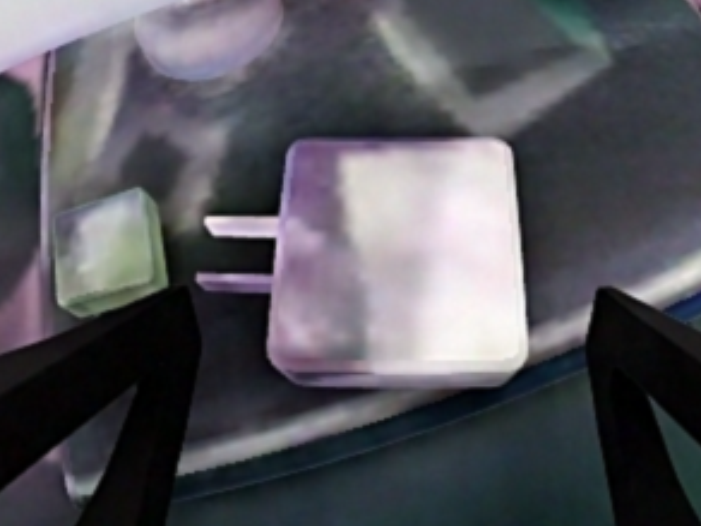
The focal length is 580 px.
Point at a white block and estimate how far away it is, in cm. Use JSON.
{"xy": [370, 308], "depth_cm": 9.9}
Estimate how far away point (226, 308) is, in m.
0.117
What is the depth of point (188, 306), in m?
0.095
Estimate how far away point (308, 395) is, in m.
0.109
